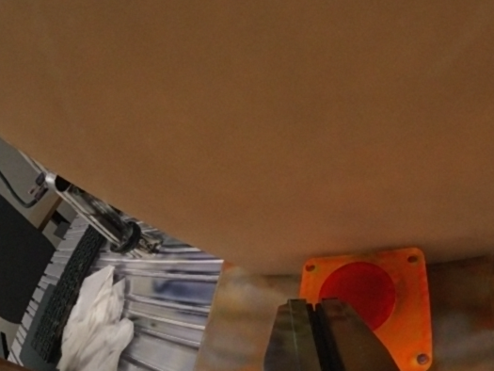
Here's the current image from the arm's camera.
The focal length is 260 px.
* **pre-approach end effector alignment for point (155, 150):** 4.7 centimeters left / 5.0 centimeters up
* **gripper line to point (239, 199), vertical (wrist cam):** 3.0 centimeters up
* **fingertip-to-point (407, 246) lateral offset:** 7.2 centimeters right
* **tool tip to point (155, 150) along axis:** 1.4 centimeters
* **side offset from the fingertips to point (239, 199):** 2.4 centimeters left
